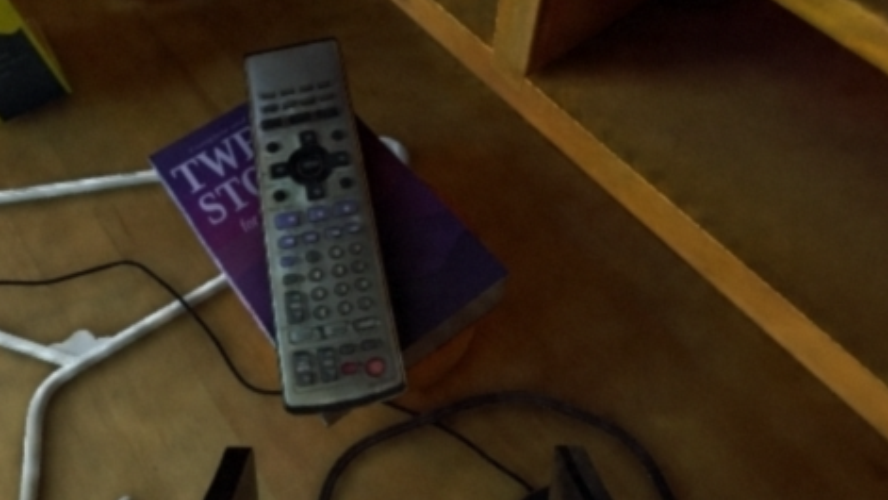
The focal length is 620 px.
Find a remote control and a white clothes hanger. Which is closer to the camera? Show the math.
Remote control: pixel (296, 199), depth ≈ 28.6 cm
White clothes hanger: pixel (91, 350), depth ≈ 35.7 cm
Compare the depths: 28.6 < 35.7
Answer: remote control
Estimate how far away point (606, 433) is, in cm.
33.0
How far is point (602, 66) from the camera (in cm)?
22.8
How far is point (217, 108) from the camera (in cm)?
43.9
